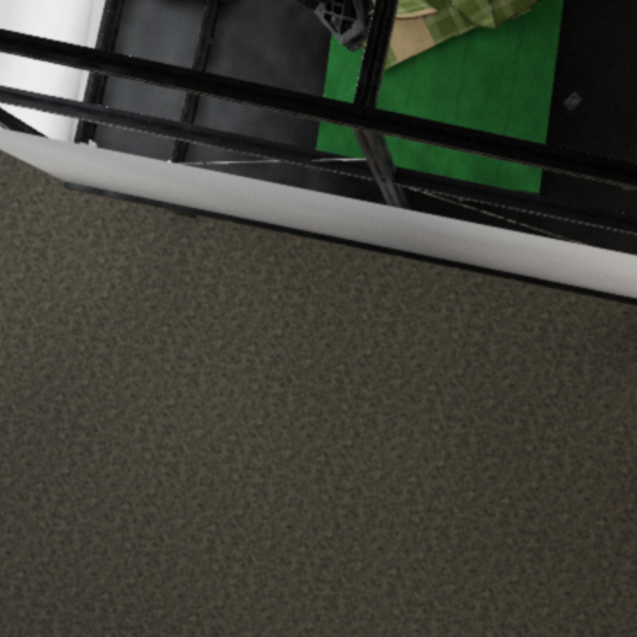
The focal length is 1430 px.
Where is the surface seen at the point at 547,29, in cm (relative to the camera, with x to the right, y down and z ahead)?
(36.3, -45.8, 227.0)

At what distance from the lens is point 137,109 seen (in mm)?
2415

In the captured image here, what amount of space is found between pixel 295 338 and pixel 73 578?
0.72 m

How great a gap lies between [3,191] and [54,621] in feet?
3.17

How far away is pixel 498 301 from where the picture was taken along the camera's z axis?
120.88 inches

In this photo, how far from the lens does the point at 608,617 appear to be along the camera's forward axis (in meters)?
3.02

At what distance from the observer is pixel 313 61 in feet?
7.83

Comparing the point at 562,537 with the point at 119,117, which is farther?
the point at 562,537

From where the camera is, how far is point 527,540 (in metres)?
3.04

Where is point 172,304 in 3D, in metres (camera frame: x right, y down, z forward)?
(-0.323, -0.030, 3.147)

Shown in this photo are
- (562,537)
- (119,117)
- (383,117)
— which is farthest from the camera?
(562,537)

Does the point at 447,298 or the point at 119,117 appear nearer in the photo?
the point at 119,117

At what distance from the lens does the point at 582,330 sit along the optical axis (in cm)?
304.9

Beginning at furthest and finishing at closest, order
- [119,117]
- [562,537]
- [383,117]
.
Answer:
[562,537]
[119,117]
[383,117]

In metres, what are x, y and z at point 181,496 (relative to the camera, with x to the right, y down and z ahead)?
(-0.301, 0.389, 3.125)

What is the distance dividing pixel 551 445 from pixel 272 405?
60.0 cm

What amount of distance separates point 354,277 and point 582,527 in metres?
0.71

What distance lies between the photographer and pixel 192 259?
3147 mm

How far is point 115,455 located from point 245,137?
155.8 centimetres

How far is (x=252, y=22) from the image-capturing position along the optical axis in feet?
7.88

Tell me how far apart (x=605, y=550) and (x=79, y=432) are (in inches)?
45.64

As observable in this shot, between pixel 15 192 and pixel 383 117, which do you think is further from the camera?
pixel 15 192

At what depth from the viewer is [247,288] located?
10.270ft
